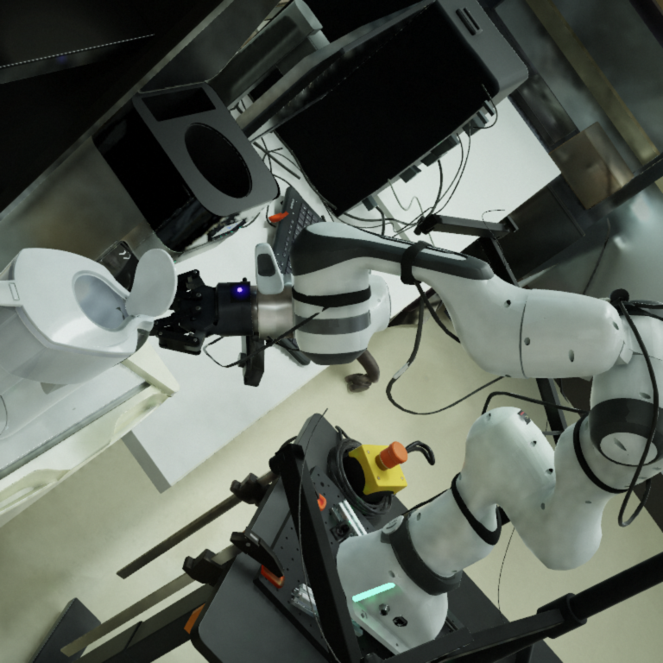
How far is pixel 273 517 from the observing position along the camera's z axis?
2011 millimetres

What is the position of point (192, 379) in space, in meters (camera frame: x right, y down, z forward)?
(-0.241, 0.083, 2.218)

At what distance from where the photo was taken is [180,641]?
2.126 m

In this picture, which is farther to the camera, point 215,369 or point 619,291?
point 215,369

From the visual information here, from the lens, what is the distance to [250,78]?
2431mm

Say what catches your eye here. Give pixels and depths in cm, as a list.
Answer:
- computer monitor [305, 61]: 222.3 cm

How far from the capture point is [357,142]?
2832mm

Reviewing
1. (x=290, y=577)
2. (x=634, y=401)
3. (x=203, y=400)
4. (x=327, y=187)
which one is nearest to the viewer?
(x=634, y=401)

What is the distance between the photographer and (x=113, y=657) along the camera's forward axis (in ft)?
7.167

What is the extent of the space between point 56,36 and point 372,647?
1.219 metres

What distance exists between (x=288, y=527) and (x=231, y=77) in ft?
3.011

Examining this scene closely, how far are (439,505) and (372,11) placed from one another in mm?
1261

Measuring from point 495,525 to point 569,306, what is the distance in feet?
1.679

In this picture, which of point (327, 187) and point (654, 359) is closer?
point (654, 359)

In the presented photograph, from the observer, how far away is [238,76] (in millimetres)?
2440

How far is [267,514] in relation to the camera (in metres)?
2.003

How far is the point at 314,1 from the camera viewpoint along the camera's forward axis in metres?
2.773

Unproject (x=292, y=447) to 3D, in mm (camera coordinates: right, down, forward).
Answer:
(-40, 119, 1312)
